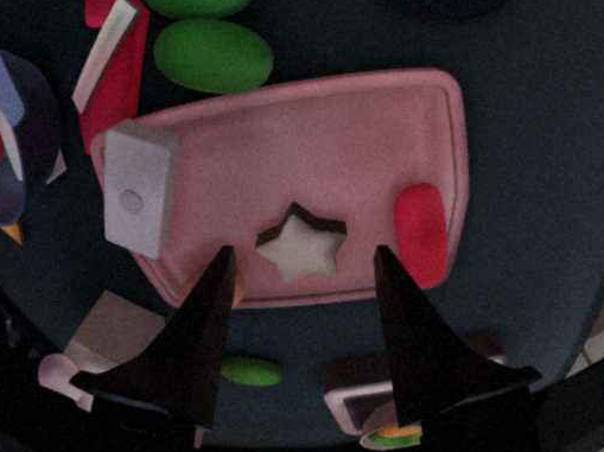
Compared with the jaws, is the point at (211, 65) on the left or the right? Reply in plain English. The point at (211, 65) lies to the gripper's left.
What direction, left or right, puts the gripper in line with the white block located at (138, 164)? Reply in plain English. With the gripper as reference, the white block located at (138, 164) sits to the left.
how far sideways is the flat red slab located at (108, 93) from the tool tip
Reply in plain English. Laterally, the flat red slab located at (108, 93) lies away from the gripper tips by 11.3 cm left.
